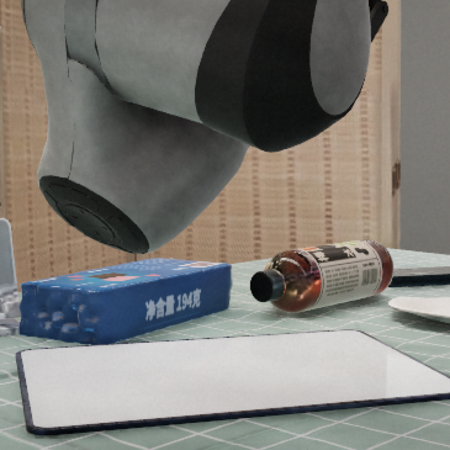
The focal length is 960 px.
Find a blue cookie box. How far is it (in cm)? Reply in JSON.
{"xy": [99, 319], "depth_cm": 79.9}
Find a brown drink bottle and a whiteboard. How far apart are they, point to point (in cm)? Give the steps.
Brown drink bottle: pixel (317, 289), depth ≈ 94.5 cm
Whiteboard: pixel (173, 370), depth ≈ 70.8 cm
Offset across the image ≈ 11.5 cm
Depth offset = 94.5 − 70.8 = 23.7 cm
Straight-line distance = √(offset across the image² + depth offset²) = √(11.5² + 23.7²) = 26.3 cm
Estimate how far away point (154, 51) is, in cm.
44.0
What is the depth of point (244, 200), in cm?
161.8
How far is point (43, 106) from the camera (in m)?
1.362
